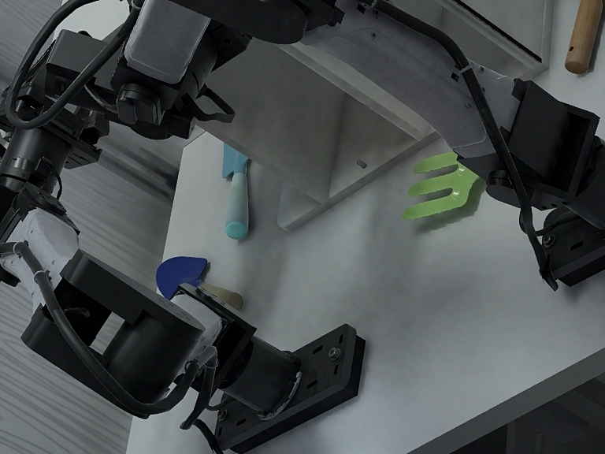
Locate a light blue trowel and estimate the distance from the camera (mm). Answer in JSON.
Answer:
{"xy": [235, 206], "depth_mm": 2399}

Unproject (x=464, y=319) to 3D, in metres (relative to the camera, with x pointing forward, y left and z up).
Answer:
(1.963, -0.147, -0.084)

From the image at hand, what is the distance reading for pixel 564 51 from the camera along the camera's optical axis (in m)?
2.053

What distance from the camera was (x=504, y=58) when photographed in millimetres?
2112

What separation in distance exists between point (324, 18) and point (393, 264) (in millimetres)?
530

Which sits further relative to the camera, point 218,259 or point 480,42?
point 218,259

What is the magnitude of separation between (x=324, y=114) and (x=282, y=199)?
0.346 feet

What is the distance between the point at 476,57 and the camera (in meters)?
2.156

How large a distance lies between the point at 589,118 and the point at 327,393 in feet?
1.401

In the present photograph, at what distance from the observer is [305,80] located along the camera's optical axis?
7.588 feet

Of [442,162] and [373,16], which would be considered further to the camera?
[442,162]

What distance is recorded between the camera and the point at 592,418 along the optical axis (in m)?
2.875

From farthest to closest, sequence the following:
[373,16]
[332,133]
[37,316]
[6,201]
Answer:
[332,133]
[6,201]
[37,316]
[373,16]

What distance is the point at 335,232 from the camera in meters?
2.236

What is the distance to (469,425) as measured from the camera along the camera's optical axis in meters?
1.885

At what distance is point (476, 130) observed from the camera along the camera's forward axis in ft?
5.633

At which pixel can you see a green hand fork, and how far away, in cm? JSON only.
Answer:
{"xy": [465, 176], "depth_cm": 206.2}

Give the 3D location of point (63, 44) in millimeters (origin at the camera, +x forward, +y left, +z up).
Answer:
(1904, 211, 161)

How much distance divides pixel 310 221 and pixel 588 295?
0.521 meters
